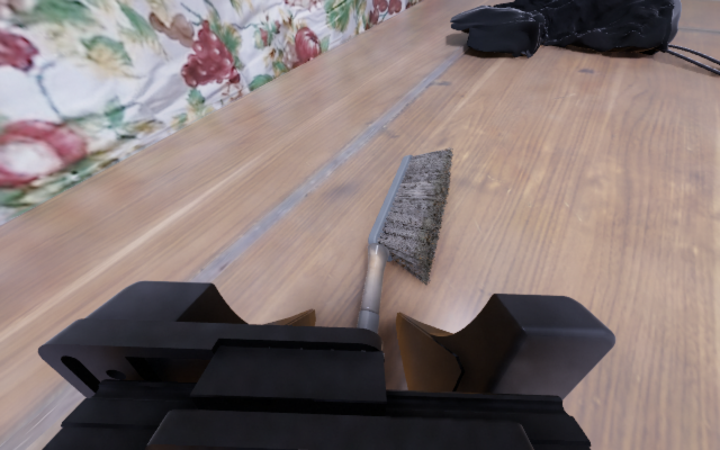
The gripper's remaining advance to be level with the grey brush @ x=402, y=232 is 50 mm.
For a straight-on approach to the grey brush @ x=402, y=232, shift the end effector 37 mm right and 40 mm up.
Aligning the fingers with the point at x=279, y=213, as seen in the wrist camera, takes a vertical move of 27 mm up.
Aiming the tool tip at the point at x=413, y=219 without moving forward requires 47 mm right and 47 mm up.
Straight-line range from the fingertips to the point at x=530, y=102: 396 mm.
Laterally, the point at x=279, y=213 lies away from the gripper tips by 89 mm left.
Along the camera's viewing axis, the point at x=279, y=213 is 242 mm out.
